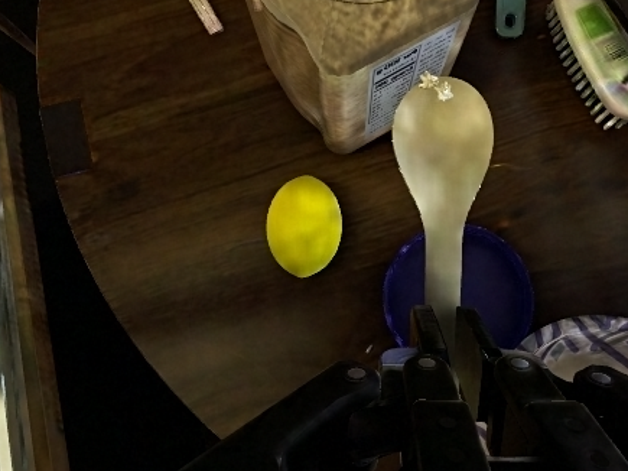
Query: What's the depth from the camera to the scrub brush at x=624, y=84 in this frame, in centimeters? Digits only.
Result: 29.1
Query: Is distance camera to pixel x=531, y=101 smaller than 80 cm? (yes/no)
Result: yes
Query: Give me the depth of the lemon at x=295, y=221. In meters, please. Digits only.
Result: 0.274
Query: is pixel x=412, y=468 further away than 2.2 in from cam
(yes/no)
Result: yes
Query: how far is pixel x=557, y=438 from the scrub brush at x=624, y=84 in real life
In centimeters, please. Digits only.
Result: 29.3
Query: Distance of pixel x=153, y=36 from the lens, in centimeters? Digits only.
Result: 35.1
